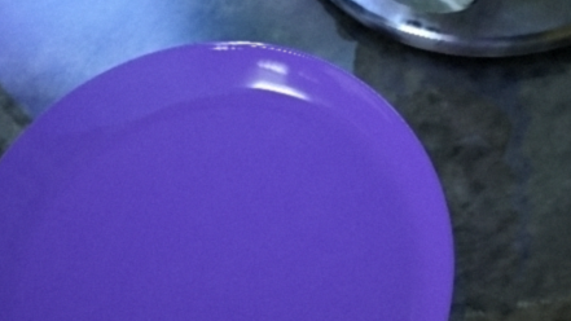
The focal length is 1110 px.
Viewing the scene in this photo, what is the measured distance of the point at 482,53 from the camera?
0.42 metres

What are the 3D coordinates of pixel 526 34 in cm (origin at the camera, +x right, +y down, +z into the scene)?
(8.9, -4.7, 40.7)

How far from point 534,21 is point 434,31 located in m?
0.04

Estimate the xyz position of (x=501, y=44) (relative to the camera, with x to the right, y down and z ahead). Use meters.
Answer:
(0.081, -0.043, 0.411)

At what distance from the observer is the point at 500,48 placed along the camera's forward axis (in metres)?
0.41

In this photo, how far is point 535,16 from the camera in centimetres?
40.9

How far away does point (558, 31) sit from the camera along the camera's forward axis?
0.41 meters

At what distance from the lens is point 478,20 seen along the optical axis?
413 mm

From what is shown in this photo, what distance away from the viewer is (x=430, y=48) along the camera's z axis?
42.6cm

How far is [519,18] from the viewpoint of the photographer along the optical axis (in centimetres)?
41.0

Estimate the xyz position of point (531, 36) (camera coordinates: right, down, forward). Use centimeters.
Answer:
(9.1, -4.6, 40.8)

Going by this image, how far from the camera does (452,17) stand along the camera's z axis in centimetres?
41.6

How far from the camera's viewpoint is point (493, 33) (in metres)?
0.41
